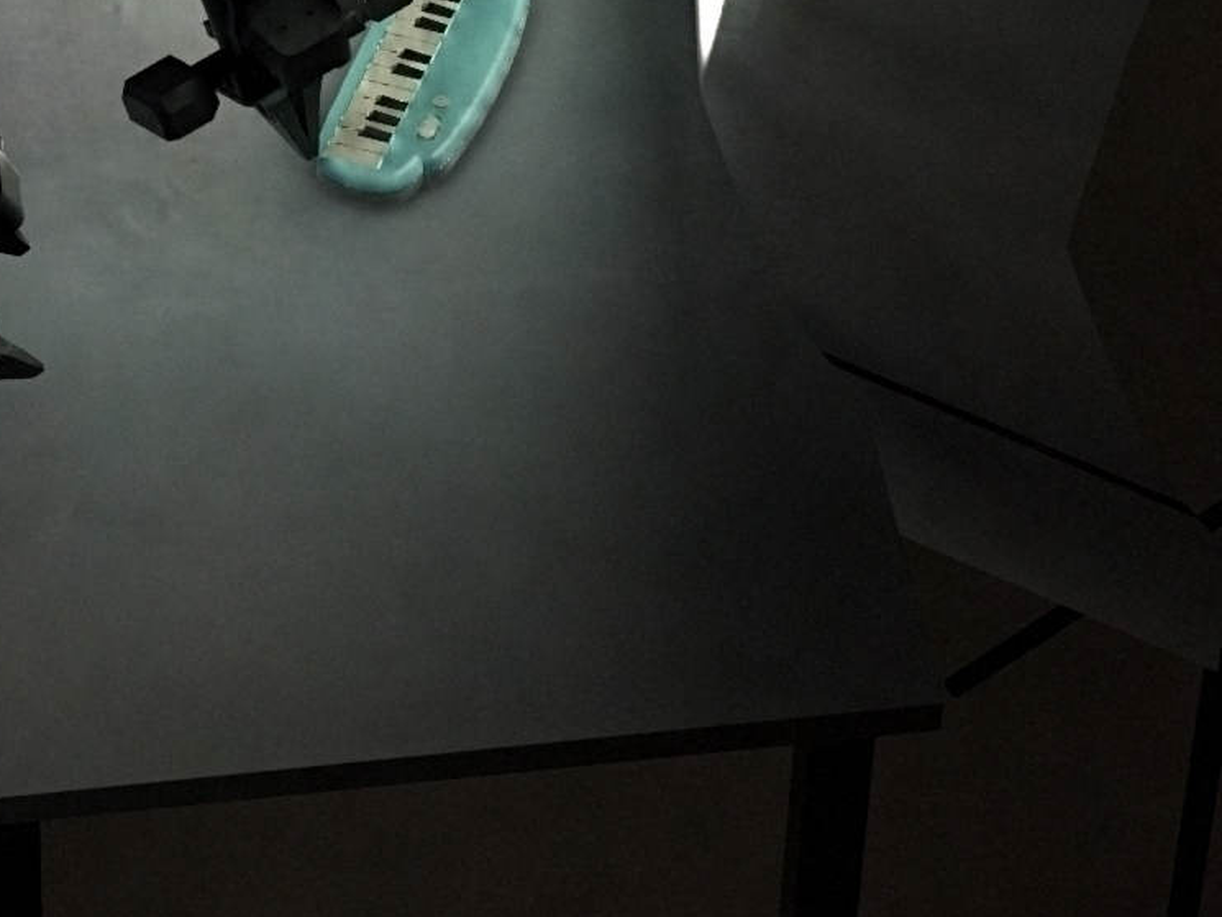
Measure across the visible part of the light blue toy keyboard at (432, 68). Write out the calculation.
True size ~ 9.6 cm
Edge pixels: (366, 36), (494, 99)
Size in the image = sqrt((494 - 366)**2 + (99 - 36)**2) = 143 px
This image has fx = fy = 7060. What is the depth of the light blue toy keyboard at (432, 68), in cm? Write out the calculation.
Distance from the camera = focal length * true size / size in the image = 7060 * 9.6 / 143 = 474.0 cm
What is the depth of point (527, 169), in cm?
442.6
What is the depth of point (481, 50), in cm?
446.7
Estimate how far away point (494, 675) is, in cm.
412.8
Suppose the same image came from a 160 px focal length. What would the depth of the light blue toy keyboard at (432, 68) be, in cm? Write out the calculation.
Distance from the camera = focal length * true size / size in the image = 160 * 9.6 / 143 = 10.7 cm
